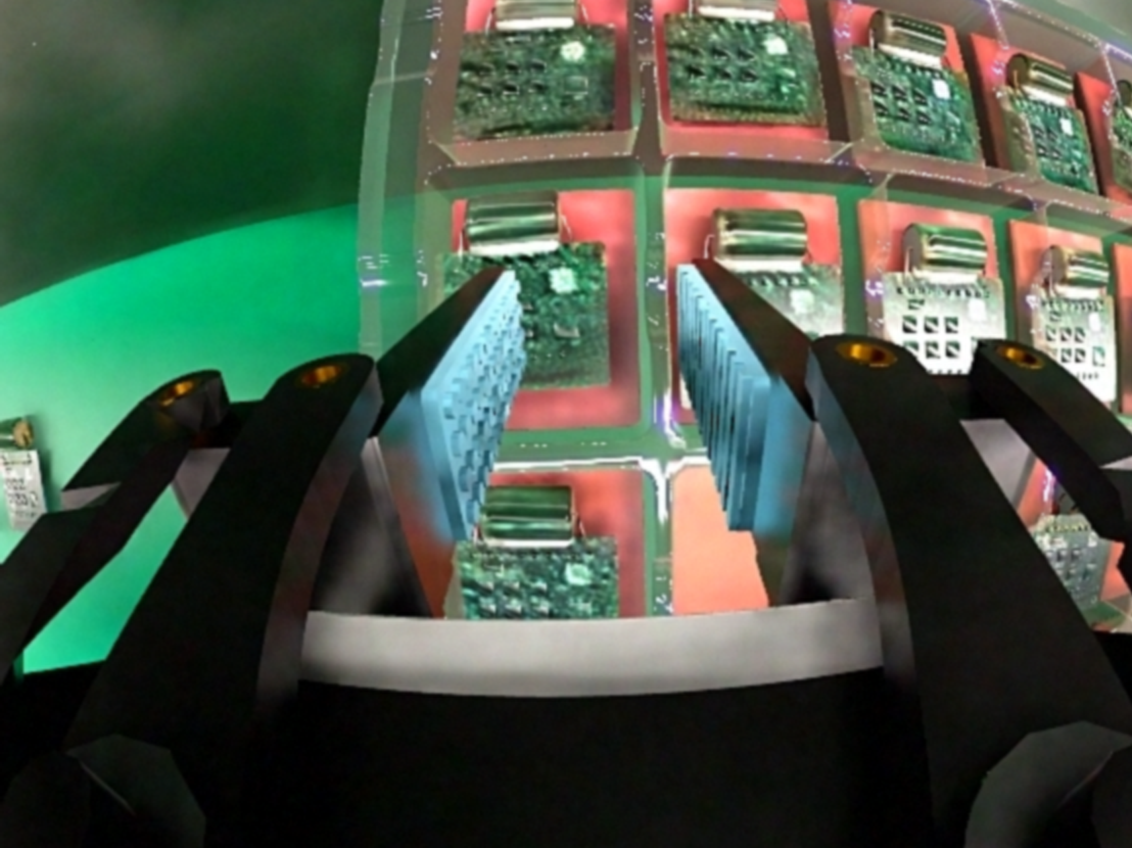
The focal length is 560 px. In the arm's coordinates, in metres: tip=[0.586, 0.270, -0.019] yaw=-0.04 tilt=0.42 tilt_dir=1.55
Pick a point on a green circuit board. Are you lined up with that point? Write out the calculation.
Green circuit board: at (561, 53)
Spot straight below the gripper: (604, 335)
Error right in the picture ≈ -0.012 m
Error up in the picture ≈ 0.096 m
Picture right, in the arm's axes = (cos(yaw), sin(yaw)) = (cos(-0.04), sin(-0.04)) = (0.999, -0.040)
Picture up, in the arm's axes = (-sin(yaw), cos(yaw)) = (0.040, 0.999)
Move = error right × picture right + error up × picture up = -0.012 × (0.999, -0.040) + 0.096 × (0.040, 0.999) = (-0.008, 0.096) m
Goal = tip + move = (0.586, 0.270) + (-0.008, 0.096) = (0.578, 0.366) m
Length of the move = √((-0.008)² + 0.096²) = 0.096 m
Lined up (within 0.02 m)? 0.096 ≥ 0.02, so no
